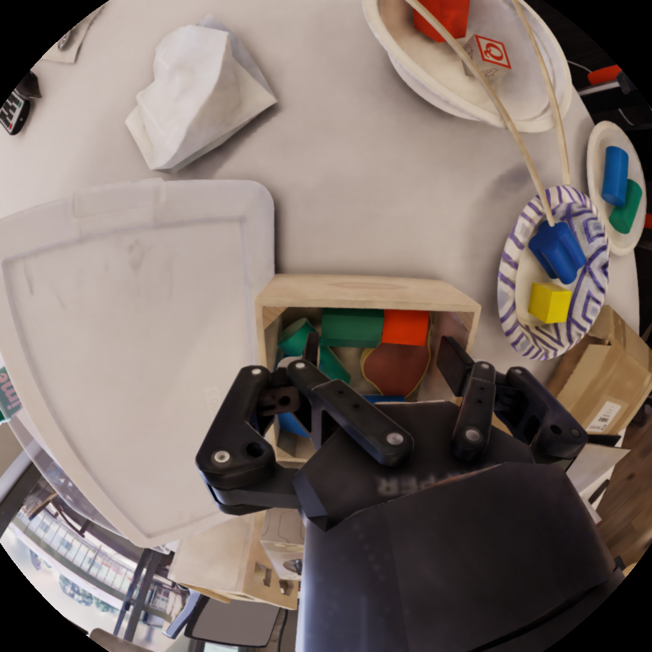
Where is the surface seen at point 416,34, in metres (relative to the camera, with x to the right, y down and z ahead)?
(0.070, -0.225, 0.111)

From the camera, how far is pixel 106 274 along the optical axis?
0.119 m

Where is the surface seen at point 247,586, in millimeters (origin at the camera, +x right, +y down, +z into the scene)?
(-93, 307, 202)

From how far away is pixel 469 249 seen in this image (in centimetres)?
18.7

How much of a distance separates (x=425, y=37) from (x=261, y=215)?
0.656 feet

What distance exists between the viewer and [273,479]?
70 millimetres

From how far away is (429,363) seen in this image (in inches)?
8.37

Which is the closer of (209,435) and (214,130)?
(209,435)

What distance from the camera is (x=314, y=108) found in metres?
0.148

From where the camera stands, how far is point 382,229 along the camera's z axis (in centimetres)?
18.4

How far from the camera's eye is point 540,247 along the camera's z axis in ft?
0.530

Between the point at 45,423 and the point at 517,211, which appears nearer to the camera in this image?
the point at 45,423

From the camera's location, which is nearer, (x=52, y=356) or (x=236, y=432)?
(x=236, y=432)

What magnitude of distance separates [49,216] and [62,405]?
0.122 meters

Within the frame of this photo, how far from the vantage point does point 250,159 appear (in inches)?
6.42

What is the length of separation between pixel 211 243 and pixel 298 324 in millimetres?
83

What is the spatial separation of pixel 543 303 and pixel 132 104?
1.305 ft
